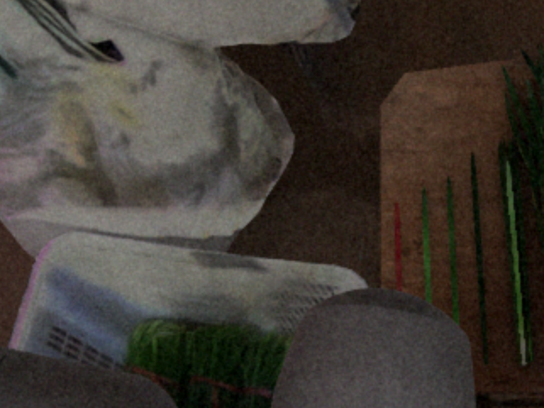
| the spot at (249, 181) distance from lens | 133 centimeters |
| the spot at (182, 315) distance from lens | 133 centimeters |
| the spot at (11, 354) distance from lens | 45 centimeters |
